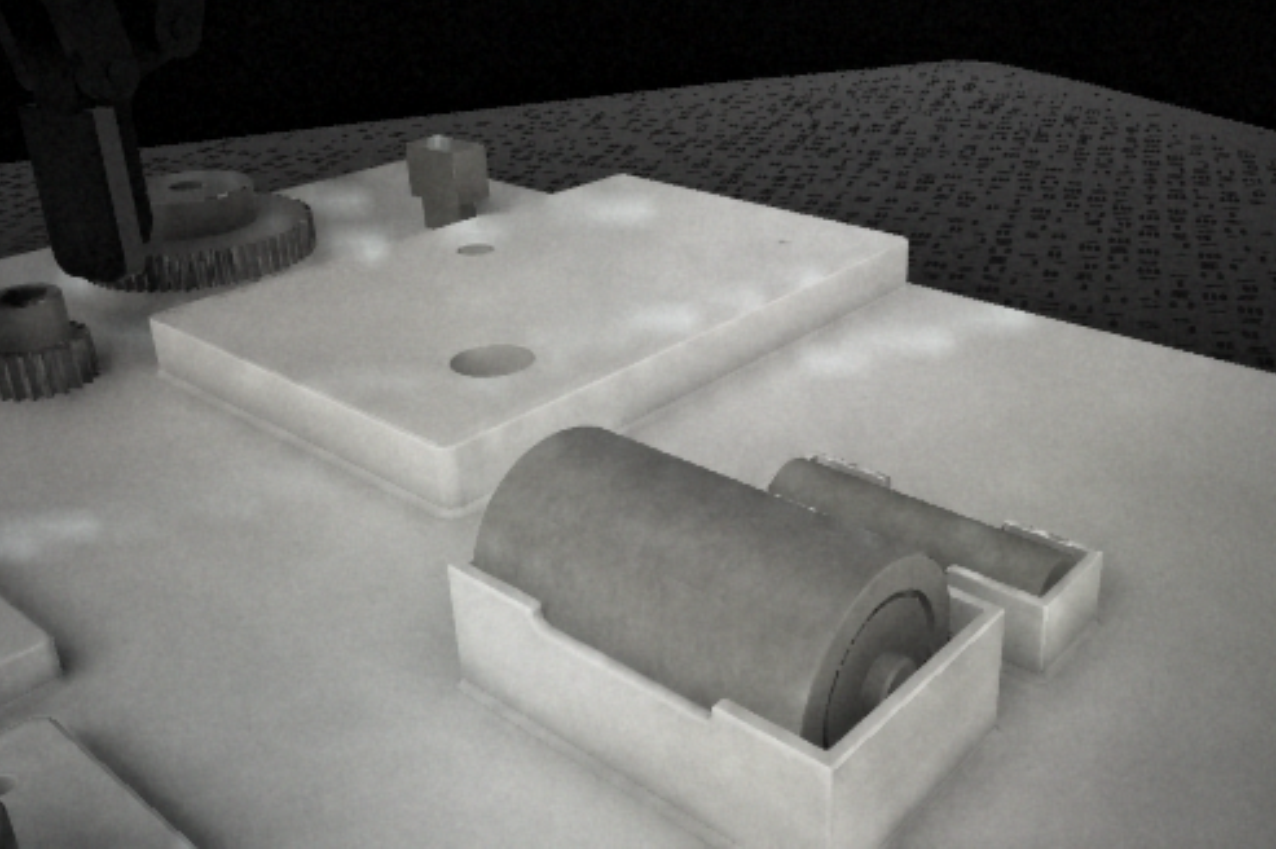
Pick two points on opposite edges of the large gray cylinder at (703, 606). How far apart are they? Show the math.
True span ≈ 2.8 cm
Edges: (672, 688), (750, 487)
Span in the image = √((750 − 672)² + (688 − 487)²) = 216 px
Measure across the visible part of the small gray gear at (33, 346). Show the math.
True span ≈ 2.6 cm
Edges: (18, 284), (47, 398)
Span in the image = √((47 − 18)² + (398 − 284)²) = 118 px
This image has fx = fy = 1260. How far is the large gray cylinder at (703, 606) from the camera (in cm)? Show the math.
Depth = focal length × true span ÷ span in the image = 1260 × 2.8 ÷ 216 = 16.3 cm
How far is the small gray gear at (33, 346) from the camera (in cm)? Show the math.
Depth = focal length × true span ÷ span in the image = 1260 × 2.6 ÷ 118 = 27.8 cm
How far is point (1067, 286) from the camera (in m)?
0.349
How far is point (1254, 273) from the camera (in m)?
0.355
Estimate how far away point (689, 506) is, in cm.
16.2
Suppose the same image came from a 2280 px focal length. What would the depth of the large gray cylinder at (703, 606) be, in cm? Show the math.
Depth = focal length × true span ÷ span in the image = 2280 × 2.8 ÷ 216 = 29.6 cm
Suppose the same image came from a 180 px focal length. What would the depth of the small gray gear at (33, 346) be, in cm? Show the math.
Depth = focal length × true span ÷ span in the image = 180 × 2.6 ÷ 118 = 4.0 cm
